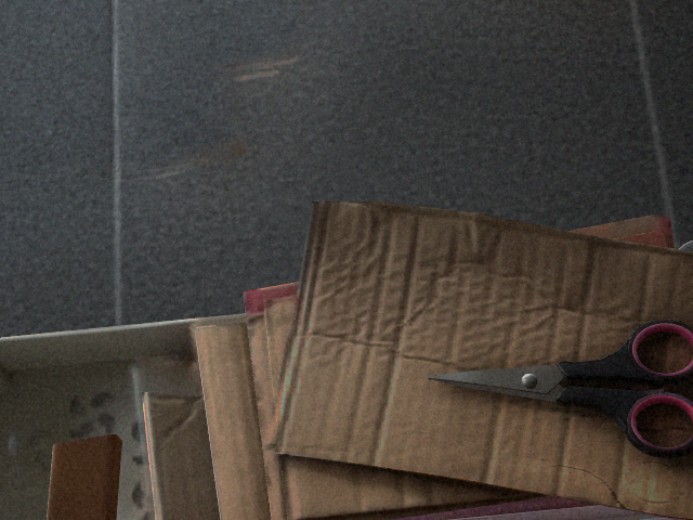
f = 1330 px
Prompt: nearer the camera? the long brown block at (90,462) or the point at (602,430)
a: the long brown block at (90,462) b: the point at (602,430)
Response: b

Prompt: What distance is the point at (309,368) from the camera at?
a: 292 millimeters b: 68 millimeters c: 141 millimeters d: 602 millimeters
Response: d

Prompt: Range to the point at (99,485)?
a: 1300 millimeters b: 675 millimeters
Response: b

